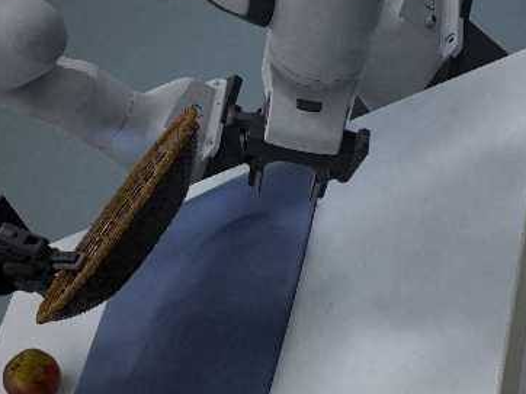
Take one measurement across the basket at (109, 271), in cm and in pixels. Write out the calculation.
Physical span ≈ 24.0 cm
Edge pixels: (63, 319), (197, 131)
Span in pixels = √((197 - 63)² + (319 - 131)²) = 231 px
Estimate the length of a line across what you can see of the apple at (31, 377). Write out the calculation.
Physical span ≈ 7.9 cm
Edge pixels: (8, 362), (56, 393)
Span in pixels = √((56 - 8)² + (393 - 362)²) = 57 px
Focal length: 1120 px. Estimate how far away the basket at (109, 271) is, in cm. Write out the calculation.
Depth = focal length × physical span / span in pixels = 1120 × 24.0 / 231 = 116.4 cm
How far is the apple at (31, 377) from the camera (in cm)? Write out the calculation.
Depth = focal length × physical span / span in pixels = 1120 × 7.9 / 57 = 155.2 cm
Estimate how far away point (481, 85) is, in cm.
117.8
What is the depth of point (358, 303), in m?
1.151
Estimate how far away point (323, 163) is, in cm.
95.6
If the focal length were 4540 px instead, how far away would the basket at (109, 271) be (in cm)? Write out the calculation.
Depth = focal length × physical span / span in pixels = 4540 × 24.0 / 231 = 471.7 cm
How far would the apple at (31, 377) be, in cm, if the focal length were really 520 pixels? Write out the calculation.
Depth = focal length × physical span / span in pixels = 520 × 7.9 / 57 = 72.1 cm
